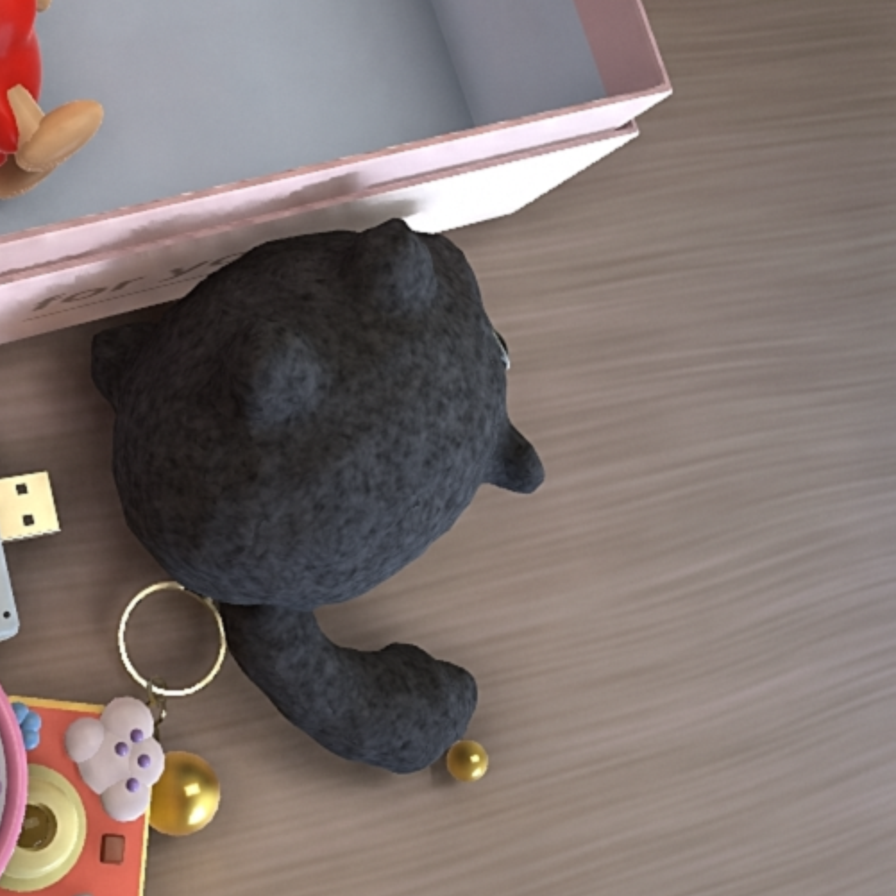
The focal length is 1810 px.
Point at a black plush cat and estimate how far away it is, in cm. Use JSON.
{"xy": [301, 469], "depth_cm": 30.9}
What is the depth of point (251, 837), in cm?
35.7
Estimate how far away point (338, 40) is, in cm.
39.2
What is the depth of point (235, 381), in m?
0.30
